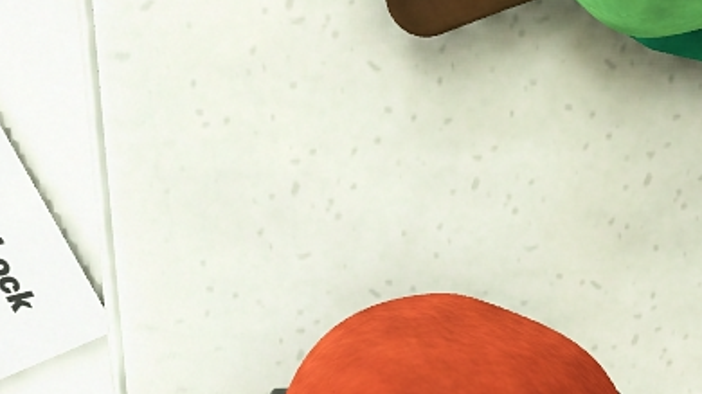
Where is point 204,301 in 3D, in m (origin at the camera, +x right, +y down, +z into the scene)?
(-0.026, 0.019, 0.194)

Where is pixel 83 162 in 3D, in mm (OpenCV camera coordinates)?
(-84, -11, 350)

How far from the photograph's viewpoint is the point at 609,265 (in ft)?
0.644

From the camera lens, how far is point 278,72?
0.183 meters

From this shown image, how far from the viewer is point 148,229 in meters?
0.190

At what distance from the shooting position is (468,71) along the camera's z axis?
0.606ft

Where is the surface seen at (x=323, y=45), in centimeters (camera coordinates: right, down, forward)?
(-0.5, -2.5, 18.2)

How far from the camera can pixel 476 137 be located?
188 mm

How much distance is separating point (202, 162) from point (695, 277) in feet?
0.308

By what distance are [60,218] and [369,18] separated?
0.662 ft

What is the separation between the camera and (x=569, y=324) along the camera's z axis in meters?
0.199

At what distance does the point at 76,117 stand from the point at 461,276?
0.188m

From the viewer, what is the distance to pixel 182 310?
0.195 meters

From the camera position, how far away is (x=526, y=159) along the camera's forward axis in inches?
7.47

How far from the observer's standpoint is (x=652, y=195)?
0.193 metres
